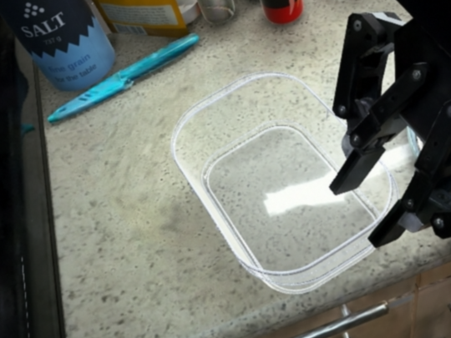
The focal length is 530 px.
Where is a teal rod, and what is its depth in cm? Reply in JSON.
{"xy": [177, 47], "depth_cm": 58.6}
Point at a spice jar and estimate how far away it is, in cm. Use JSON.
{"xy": [218, 4], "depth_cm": 58.6}
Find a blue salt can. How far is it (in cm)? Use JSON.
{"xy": [74, 56], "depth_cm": 56.6}
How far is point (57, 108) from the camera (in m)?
0.592
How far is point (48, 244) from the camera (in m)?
0.470
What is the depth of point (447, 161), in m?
0.261
